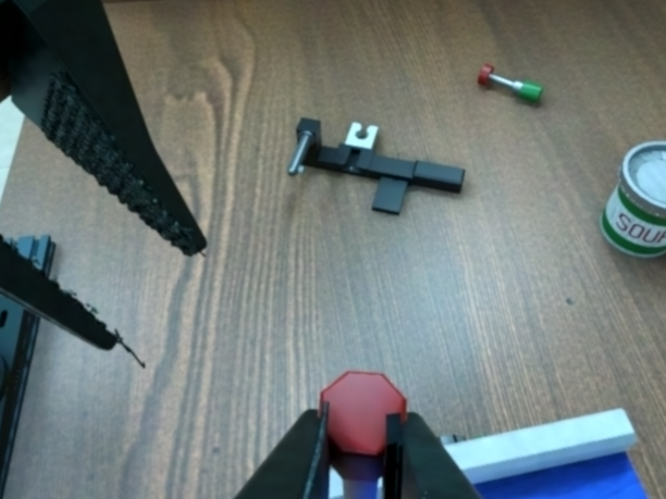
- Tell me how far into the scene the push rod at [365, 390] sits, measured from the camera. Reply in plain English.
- Roughly 9.0 centimeters from the viewpoint.
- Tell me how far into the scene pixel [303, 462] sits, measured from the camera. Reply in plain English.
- The depth is 7.3 centimeters.
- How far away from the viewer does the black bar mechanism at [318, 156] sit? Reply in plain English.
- 58.7 centimeters from the camera.
